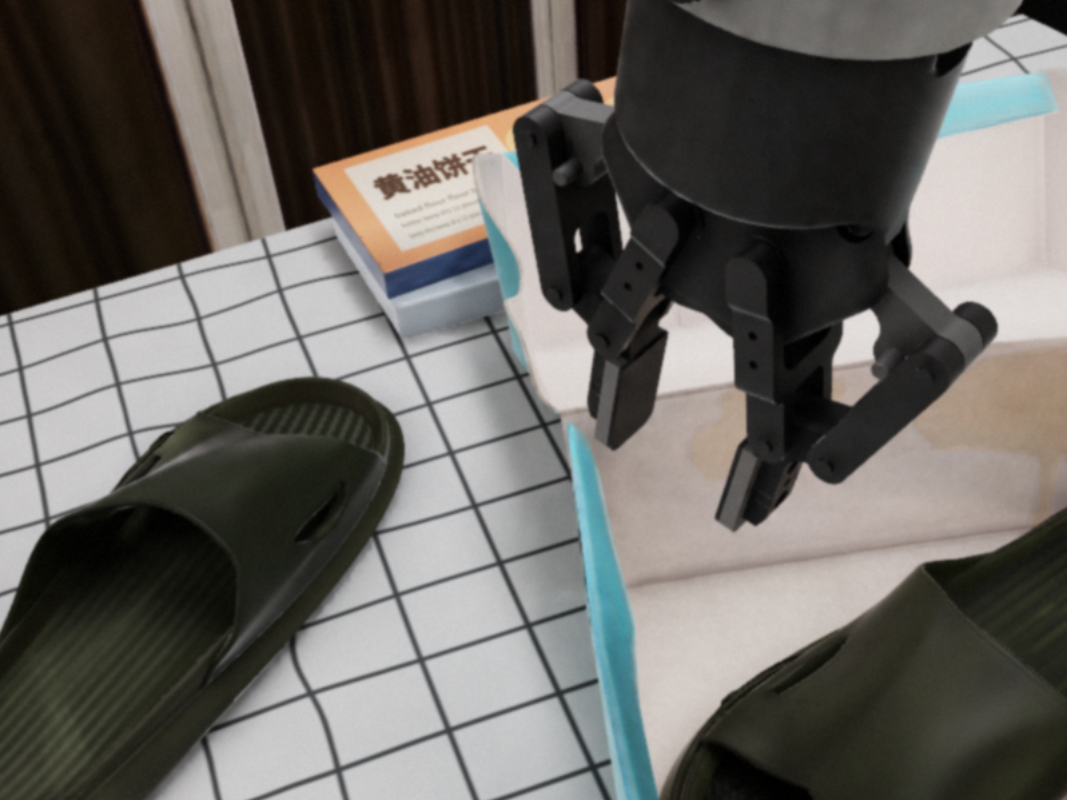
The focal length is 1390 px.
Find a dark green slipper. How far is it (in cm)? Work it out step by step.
Position in the image: (152, 679)
Endpoints: (39, 538), (228, 707)
Size in the image = √((228 - 39)² + (707 - 538)²) = 254 px
Physical size ≈ 10.8 cm
Distance from the camera = focal length · physical size / size in the image = 1390 · 10.8 / 254 = 59.1 cm
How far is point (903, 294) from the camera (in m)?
0.328
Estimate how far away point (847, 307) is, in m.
0.332
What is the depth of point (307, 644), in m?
0.592
